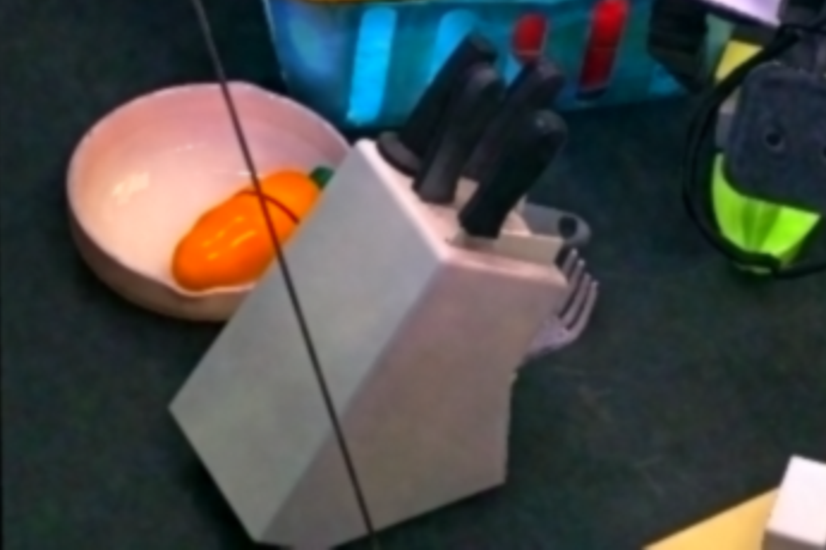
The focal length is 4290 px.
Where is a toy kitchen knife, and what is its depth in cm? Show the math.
Pixel: (463, 132)
Edges: (433, 205), (488, 62)
Size in pixels = √((488 − 433)² + (205 − 62)²) = 153 px
True size ≈ 5.6 cm
Distance from the camera = focal length × true size / size in pixels = 4290 × 5.6 / 153 = 157.0 cm
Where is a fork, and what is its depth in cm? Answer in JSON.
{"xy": [539, 347], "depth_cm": 158.0}
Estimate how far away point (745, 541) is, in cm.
146.5
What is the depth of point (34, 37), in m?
1.801
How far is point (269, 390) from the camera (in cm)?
157.3
